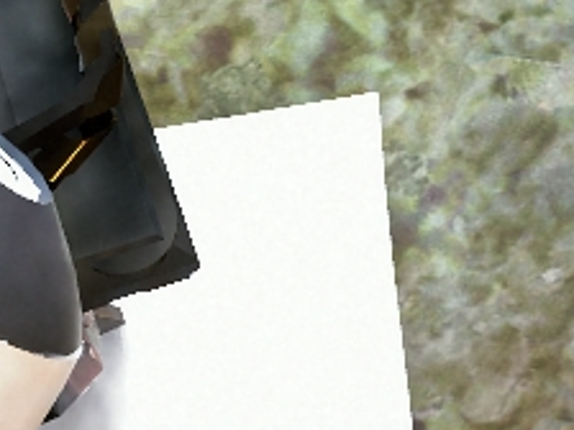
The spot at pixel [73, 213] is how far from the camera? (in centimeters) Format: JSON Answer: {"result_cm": 35.3}
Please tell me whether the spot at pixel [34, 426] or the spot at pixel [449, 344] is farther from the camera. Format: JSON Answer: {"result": "spot at pixel [449, 344]"}
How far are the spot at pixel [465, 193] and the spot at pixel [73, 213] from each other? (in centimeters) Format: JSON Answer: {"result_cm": 26.8}
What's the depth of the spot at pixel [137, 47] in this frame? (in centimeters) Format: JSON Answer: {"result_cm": 59.6}
